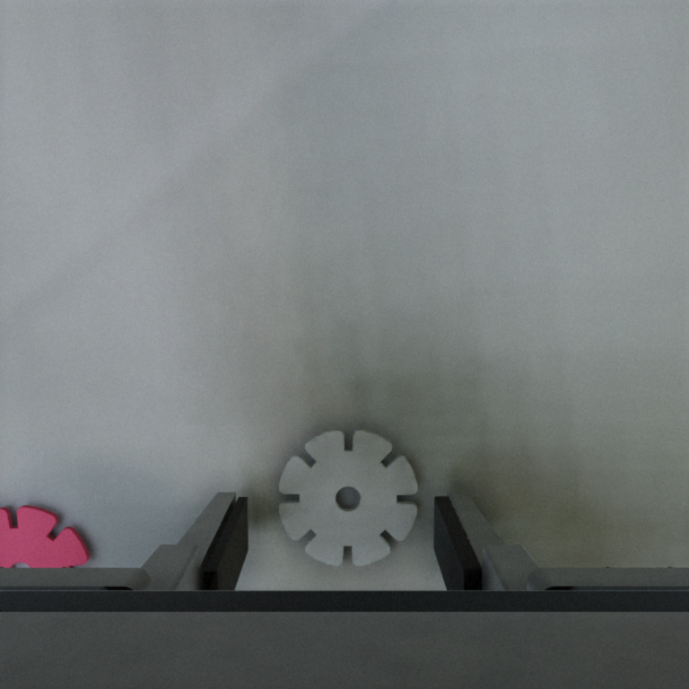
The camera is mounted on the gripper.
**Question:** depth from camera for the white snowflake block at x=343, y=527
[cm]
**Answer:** 18.7 cm

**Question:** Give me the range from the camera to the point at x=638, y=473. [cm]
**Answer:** 18.8 cm

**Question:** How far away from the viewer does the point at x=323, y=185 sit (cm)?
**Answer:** 18.2 cm

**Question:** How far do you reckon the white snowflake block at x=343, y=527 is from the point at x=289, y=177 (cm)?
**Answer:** 8.1 cm

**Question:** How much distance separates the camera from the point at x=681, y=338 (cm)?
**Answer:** 18.5 cm

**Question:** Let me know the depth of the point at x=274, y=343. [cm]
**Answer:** 18.5 cm

